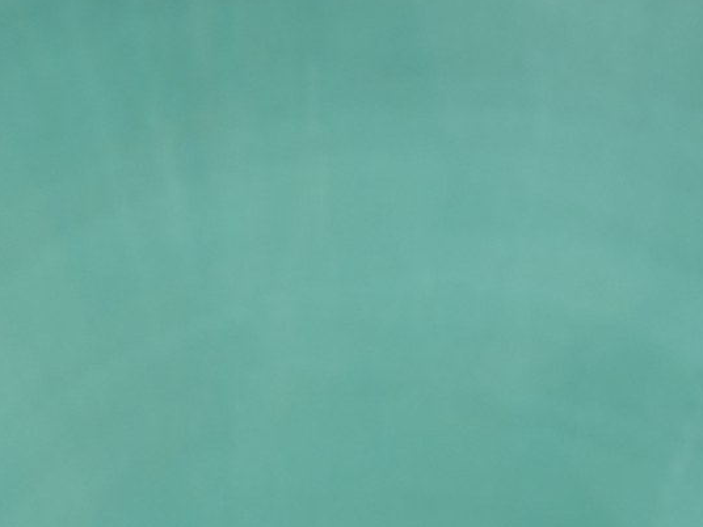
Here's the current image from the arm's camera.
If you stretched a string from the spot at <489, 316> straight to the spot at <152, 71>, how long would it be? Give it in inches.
1.3 inches
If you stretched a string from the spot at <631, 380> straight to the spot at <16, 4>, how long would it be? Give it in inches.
2.0 inches
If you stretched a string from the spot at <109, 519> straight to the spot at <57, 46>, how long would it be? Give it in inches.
1.7 inches
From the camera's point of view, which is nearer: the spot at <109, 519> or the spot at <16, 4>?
the spot at <16, 4>
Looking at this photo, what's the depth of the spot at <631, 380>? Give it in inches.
3.8 inches
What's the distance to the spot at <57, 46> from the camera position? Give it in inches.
2.9 inches
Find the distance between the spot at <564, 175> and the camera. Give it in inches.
3.3 inches
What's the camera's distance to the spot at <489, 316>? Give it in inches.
3.8 inches
